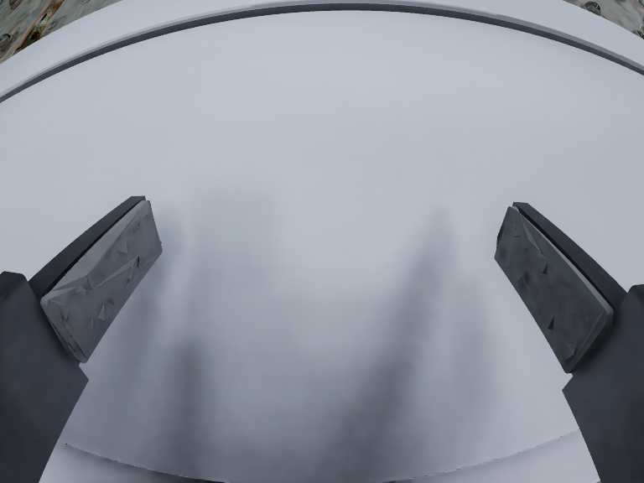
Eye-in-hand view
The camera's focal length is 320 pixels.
Tell me which of the point at (508, 22) and the point at (219, 382) sits nearer to the lens. The point at (219, 382) is nearer.
I want to know how far the point at (77, 455) is from the camera. About 0.096 meters from the camera.
Check which of the point at (59, 76) and the point at (500, 283) is farther from the camera. The point at (59, 76) is deeper.
